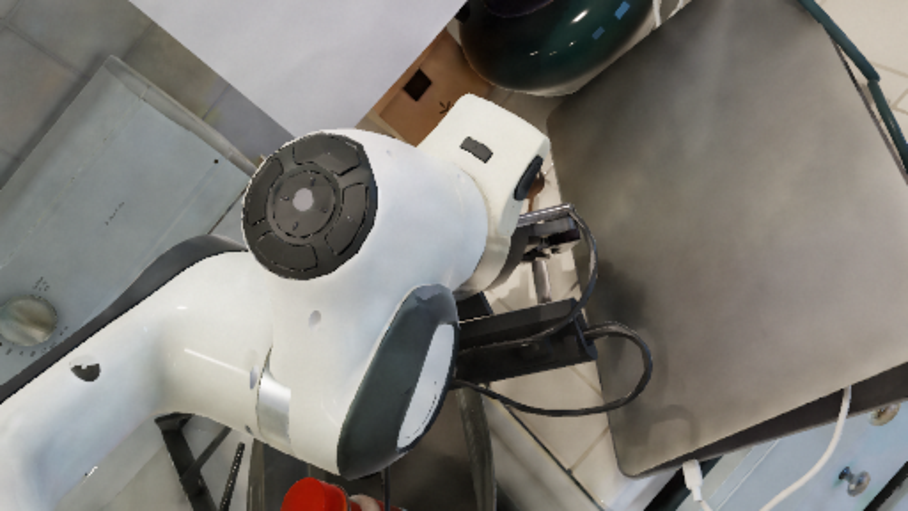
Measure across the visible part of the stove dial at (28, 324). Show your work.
Physical span ≈ 5.2 cm
Endpoints: (28, 296), (28, 345)
Span in pixels = 345 - 296 = 49 px
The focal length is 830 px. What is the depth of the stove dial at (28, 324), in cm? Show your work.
Depth = focal length · physical span / span in pixels = 830 · 5.2 / 49 = 88.1 cm
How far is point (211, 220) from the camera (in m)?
0.871
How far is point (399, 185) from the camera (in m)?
0.382
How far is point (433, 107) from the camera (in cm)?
84.0
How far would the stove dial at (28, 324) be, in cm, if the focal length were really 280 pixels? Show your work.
Depth = focal length · physical span / span in pixels = 280 · 5.2 / 49 = 29.7 cm
